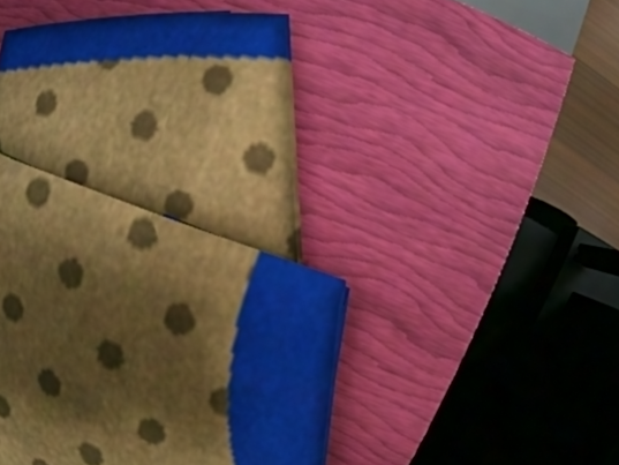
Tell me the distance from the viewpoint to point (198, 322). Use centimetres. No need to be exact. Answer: ~12 centimetres
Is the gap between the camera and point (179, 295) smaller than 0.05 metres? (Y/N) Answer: N
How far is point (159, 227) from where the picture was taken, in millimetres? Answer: ~121 millimetres
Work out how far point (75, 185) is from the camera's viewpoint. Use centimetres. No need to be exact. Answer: ~12 centimetres
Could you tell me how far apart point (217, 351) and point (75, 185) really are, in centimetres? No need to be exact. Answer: ~6 centimetres
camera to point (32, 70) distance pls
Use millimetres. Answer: ~130 millimetres
